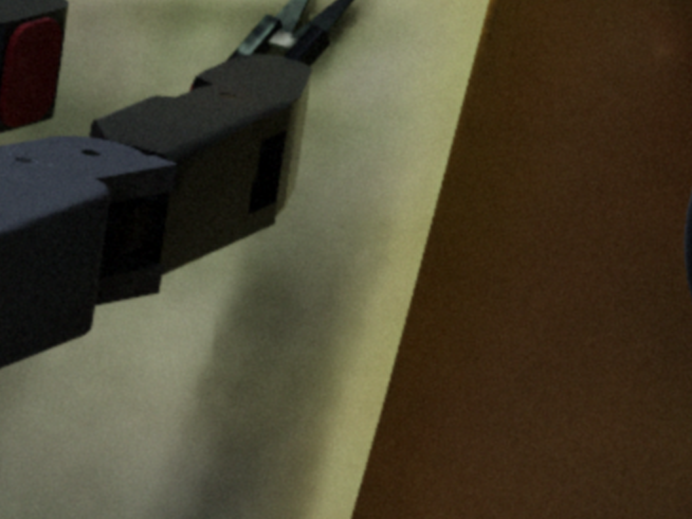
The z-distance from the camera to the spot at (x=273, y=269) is 2.5 meters.
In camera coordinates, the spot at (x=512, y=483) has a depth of 2.4 meters.
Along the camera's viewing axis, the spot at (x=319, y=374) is 2.4 meters out.
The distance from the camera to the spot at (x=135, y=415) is 2.4 meters.
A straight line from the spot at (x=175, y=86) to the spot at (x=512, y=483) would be 0.2 meters long.
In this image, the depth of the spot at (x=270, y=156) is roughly 2.4 meters.
